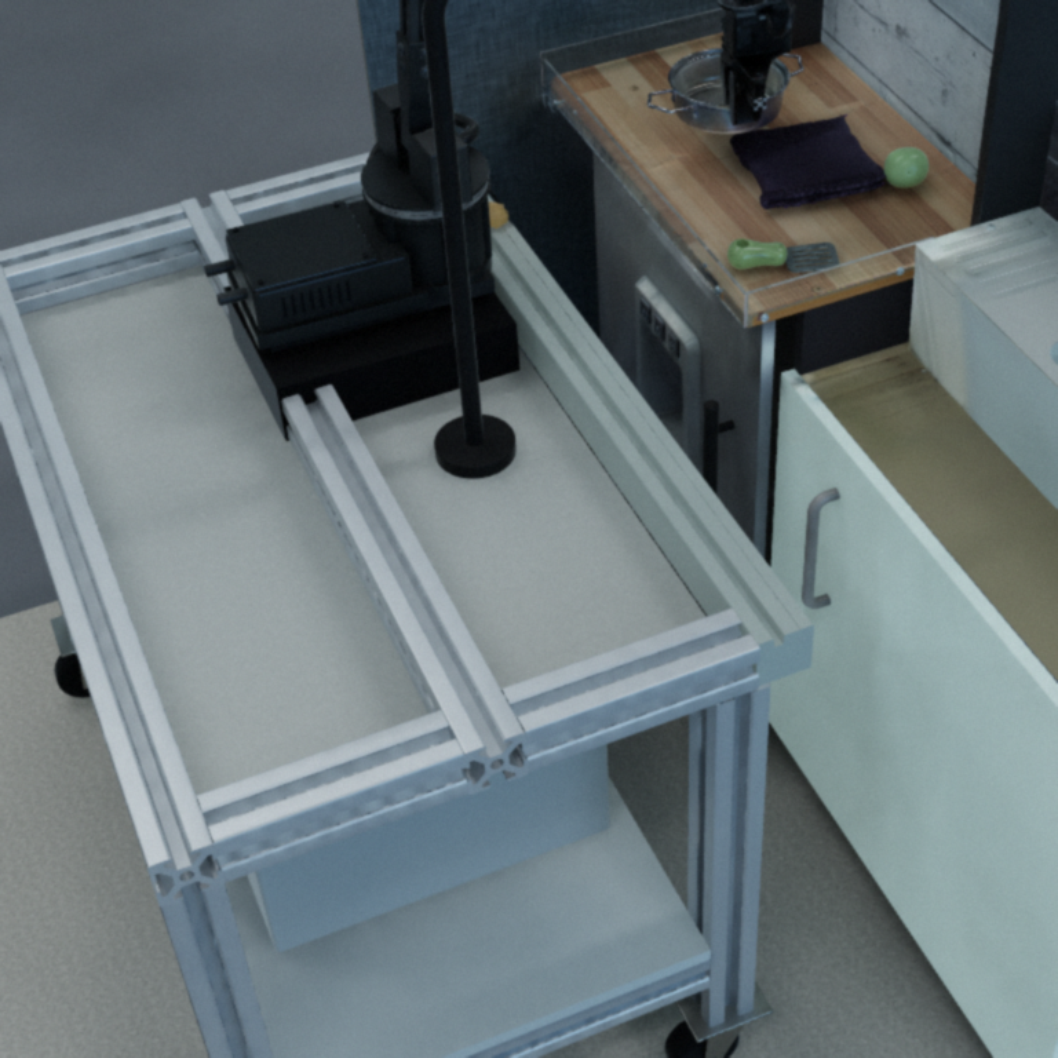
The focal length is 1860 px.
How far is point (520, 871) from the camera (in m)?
1.426
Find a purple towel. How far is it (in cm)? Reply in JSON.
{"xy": [838, 168], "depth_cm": 150.3}
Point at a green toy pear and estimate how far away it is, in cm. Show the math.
Position in the image: (907, 171)
Endpoints: (884, 168), (928, 168)
Size in pixels = 928 − 884 = 44 px
True size ≈ 3.4 cm
Depth = focal length × true size ÷ size in pixels = 1860 × 3.4 ÷ 44 = 143.7 cm
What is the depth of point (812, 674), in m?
1.591
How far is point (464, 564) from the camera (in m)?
1.284
